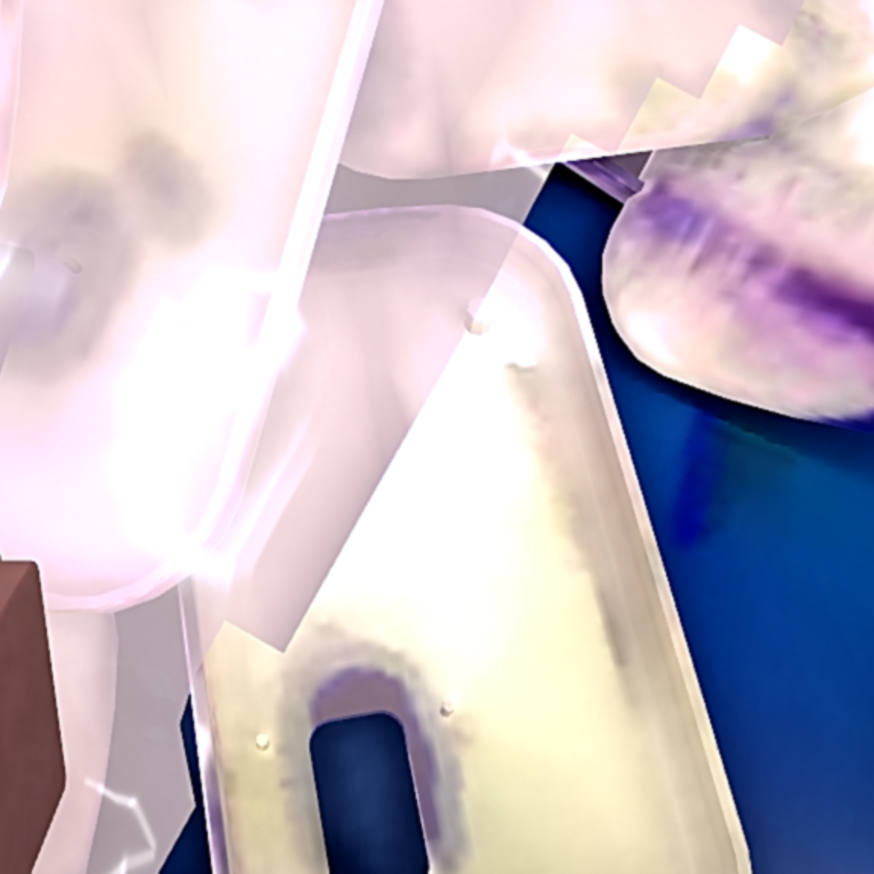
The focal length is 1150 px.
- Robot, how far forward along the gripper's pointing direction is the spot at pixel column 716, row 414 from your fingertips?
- About 5.1 cm
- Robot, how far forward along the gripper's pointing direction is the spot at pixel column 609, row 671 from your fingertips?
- About 2.4 cm
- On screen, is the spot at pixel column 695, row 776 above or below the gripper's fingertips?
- Below
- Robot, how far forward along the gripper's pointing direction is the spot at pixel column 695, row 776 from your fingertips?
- About 1.5 cm
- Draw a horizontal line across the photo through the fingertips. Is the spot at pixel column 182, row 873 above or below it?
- Below
